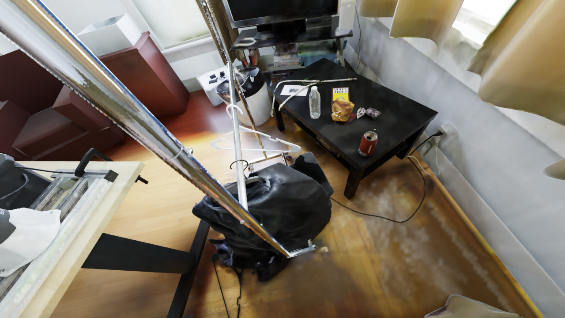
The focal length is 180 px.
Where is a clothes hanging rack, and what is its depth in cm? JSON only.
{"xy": [18, 24], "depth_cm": 8.7}
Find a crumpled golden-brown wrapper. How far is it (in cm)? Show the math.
Pixel: (339, 109)
Edge pixels: (336, 120), (345, 100)
Size in the image = sqrt((345 - 336)**2 + (120 - 100)**2) = 22 px
True size ~ 12.1 cm
Depth = focal length * true size / size in the image = 180 * 12.1 / 22 = 99.0 cm
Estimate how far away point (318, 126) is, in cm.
104.0
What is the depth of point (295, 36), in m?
1.533
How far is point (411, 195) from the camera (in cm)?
114.4
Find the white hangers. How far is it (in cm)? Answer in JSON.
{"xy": [241, 128], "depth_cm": 66.4}
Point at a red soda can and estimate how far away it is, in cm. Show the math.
Pixel: (368, 143)
Edge pixels: (362, 156), (372, 131)
Size in the image = sqrt((372 - 362)**2 + (156 - 131)**2) = 27 px
True size ~ 12.8 cm
Depth = focal length * true size / size in the image = 180 * 12.8 / 27 = 85.3 cm
